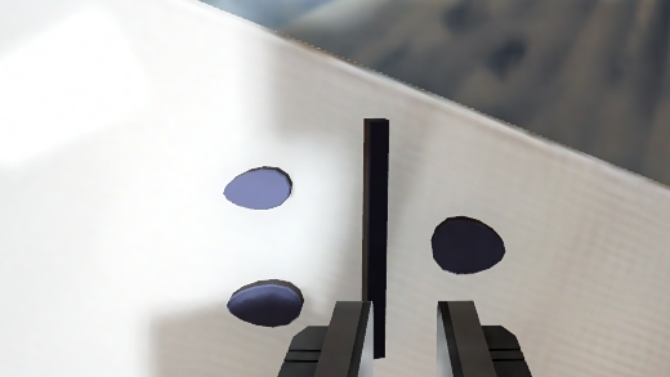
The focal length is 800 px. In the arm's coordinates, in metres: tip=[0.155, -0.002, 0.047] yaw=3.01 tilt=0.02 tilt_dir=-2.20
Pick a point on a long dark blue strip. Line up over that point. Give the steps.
Long dark blue strip: pixel (378, 176)
Spot straight below the gripper: (403, 311)
Error right in the image ≈ -0.005 m
Error up in the image ≈ 0.032 m
Image right, in the arm's axes = (cos(yaw), sin(yaw)) = (cos(3.01), sin(3.01)) = (-0.991, 0.131)
Image up, in the arm's axes = (-sin(yaw), cos(yaw)) = (-0.131, -0.991)
Move = error right × image right + error up × image up = -0.005 × (-0.991, 0.131) + 0.032 × (-0.131, -0.991) = (0.001, -0.032) m
Goal = tip + move = (0.155, -0.002) + (0.001, -0.032) = (0.156, -0.034) m
Length of the move = √(0.001² + (-0.032)²) = 0.032 m
Lined up already (within 0.02 m)? 0.032 ≥ 0.02, so no
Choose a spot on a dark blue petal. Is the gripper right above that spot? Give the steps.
Dark blue petal: pixel (266, 304)
Spot straight below the gripper: (403, 311)
Error right in the image ≈ -0.029 m
Error up in the image ≈ 0.003 m
Image right, in the arm's axes = (cos(yaw), sin(yaw)) = (cos(3.01), sin(3.01)) = (-0.991, 0.131)
Image up, in the arm's axes = (-sin(yaw), cos(yaw)) = (-0.131, -0.991)
Move = error right × image right + error up × image up = -0.029 × (-0.991, 0.131) + 0.003 × (-0.131, -0.991) = (0.028, -0.007) m
Goal = tip + move = (0.155, -0.002) + (0.028, -0.007) = (0.183, -0.009) m
Length of the move = √(0.028² + (-0.007)²) = 0.029 m
Lined up (within 0.02 m)? 0.029 ≥ 0.02, so no
